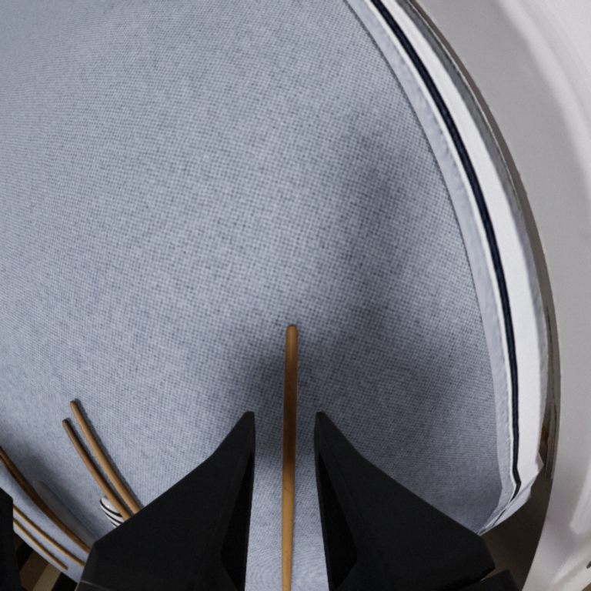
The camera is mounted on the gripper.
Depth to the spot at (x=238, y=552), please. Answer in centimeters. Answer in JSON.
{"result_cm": 6.5}

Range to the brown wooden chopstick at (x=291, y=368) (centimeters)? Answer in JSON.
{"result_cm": 10.7}

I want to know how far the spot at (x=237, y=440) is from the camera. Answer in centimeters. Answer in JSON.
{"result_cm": 7.6}

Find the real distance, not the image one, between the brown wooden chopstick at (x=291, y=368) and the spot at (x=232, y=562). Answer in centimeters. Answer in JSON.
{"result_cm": 7.2}

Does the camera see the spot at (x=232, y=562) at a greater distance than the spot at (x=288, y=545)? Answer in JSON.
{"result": false}

